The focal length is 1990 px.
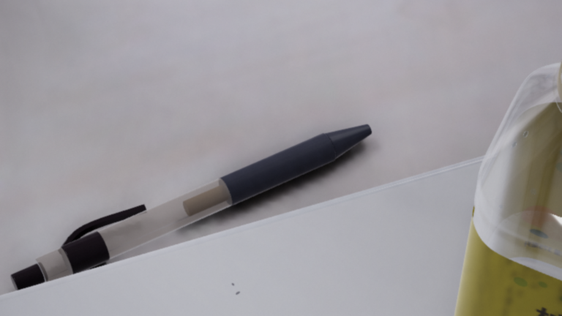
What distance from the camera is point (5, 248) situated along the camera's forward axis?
27.67 inches

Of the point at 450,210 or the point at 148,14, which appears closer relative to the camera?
the point at 450,210

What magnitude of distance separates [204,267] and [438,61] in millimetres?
159

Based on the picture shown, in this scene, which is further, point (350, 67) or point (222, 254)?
point (350, 67)

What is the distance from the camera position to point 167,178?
0.721 meters

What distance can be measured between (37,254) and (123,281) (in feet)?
0.249

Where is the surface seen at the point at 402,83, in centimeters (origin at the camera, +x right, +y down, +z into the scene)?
(4.6, -2.8, 74.6)

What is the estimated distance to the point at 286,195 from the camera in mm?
717

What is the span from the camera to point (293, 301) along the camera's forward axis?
0.632 meters

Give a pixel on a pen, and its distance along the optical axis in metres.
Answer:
(231, 187), 0.707 metres

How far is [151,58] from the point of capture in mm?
751

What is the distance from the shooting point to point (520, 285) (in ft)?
1.735

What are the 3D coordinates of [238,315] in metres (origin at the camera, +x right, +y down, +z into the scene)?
(-0.013, 0.050, 0.628)

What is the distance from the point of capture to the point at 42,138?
0.730 m

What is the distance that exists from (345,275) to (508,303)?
0.350ft

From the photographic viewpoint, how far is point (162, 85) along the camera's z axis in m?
0.744

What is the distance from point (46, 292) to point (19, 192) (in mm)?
92

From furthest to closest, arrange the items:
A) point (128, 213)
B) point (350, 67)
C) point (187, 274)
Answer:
point (350, 67) → point (128, 213) → point (187, 274)
